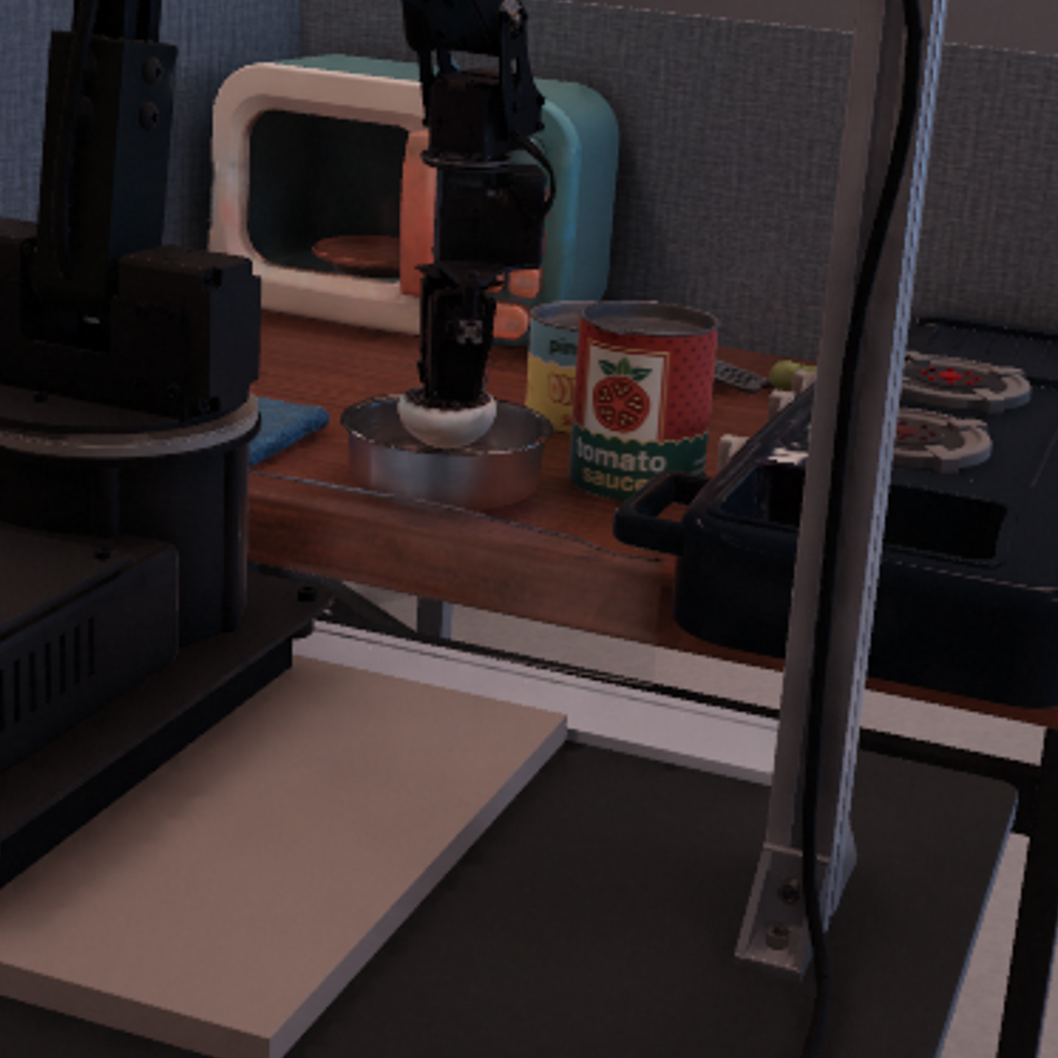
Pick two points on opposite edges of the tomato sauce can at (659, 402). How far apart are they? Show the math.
True span ~ 6.4 cm
Edge pixels: (573, 396), (711, 406)
Apparent span = sqrt((711 - 573)**2 + (406 - 396)**2) = 138 px
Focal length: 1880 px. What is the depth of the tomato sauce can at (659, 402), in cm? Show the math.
Distance from the camera = focal length * true span / apparent span = 1880 * 6.4 / 138 = 87.2 cm
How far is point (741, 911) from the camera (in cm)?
54.5
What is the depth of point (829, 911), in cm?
53.9
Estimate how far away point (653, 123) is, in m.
1.165
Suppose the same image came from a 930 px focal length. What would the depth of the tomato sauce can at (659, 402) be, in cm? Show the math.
Distance from the camera = focal length * true span / apparent span = 930 * 6.4 / 138 = 43.1 cm
